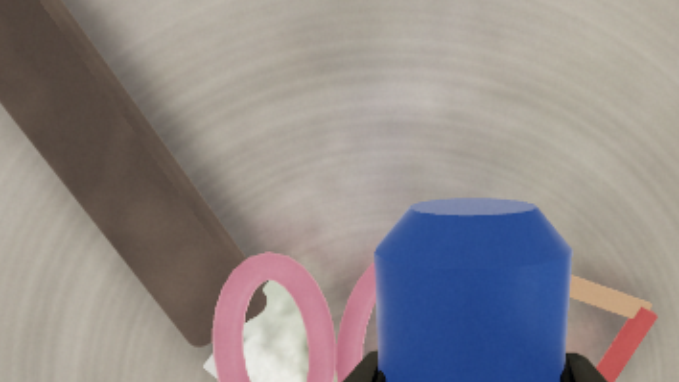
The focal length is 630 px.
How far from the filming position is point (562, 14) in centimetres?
17.0

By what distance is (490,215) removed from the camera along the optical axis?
0.257ft

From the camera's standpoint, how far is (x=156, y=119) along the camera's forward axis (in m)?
0.187

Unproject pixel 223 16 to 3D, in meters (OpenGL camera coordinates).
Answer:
(-0.029, 0.046, -0.180)

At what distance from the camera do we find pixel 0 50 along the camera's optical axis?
0.559 ft

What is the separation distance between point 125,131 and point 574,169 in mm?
122

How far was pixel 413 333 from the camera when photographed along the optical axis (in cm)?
8.0

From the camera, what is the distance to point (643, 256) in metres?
0.179

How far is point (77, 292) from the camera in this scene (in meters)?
0.198

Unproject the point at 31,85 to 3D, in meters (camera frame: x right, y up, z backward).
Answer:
(-0.072, 0.025, -0.171)

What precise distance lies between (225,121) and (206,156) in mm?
11

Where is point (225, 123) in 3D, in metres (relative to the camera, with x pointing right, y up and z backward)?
(-0.029, 0.018, -0.185)

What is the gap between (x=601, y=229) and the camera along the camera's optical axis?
0.179 metres

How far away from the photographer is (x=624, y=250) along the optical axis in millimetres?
180
